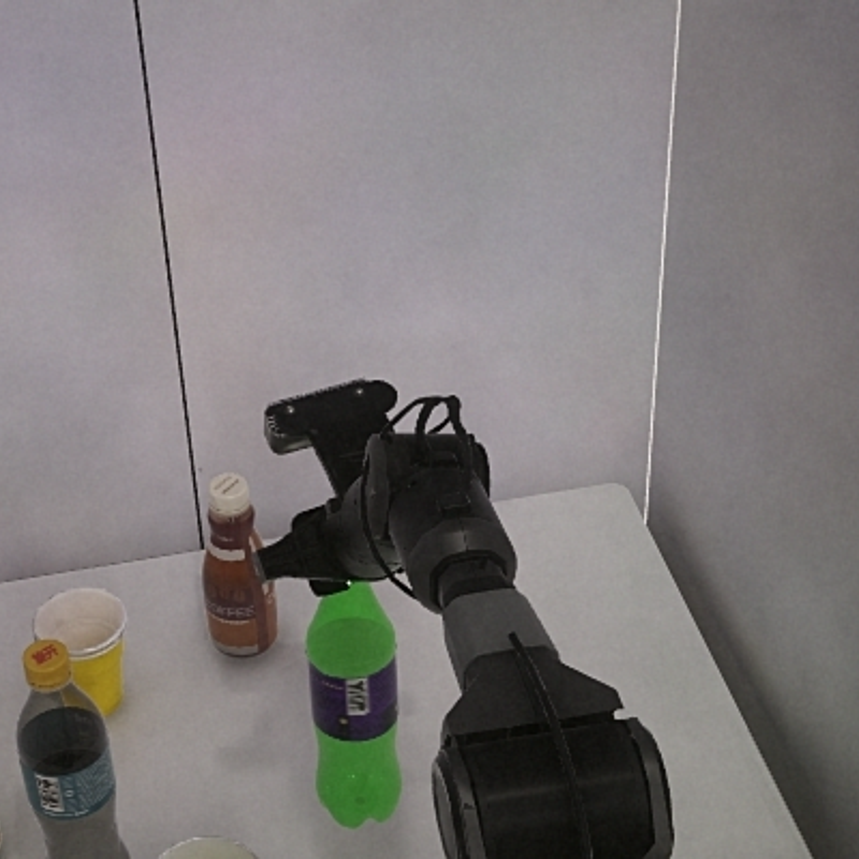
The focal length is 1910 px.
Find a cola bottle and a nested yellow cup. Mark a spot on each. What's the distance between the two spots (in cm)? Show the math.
Cola bottle: at (74, 754), depth ~ 126.3 cm
Nested yellow cup: at (86, 623), depth ~ 153.3 cm
Difference across the image ~ 6.0 cm
Depth difference = 153.3 - 126.3 = 27.0 cm
Distance = sqrt(difference across the image**2 + depth difference**2) = sqrt(6.0**2 + 27.0**2) = 27.7 cm
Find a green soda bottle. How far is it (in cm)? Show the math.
Pixel: (351, 761)
Edge pixels: (311, 708), (399, 702)
Size in the image = sqrt((399 - 311)**2 + (708 - 702)**2) = 88 px
Actual size ~ 6.1 cm
Depth = focal length * actual size / size in the image = 1910 * 6.1 / 88 = 132.4 cm
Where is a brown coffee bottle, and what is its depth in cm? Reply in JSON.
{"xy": [241, 608], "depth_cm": 152.6}
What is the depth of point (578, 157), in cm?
149.5
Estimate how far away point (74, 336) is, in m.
1.527
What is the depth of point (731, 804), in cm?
140.9
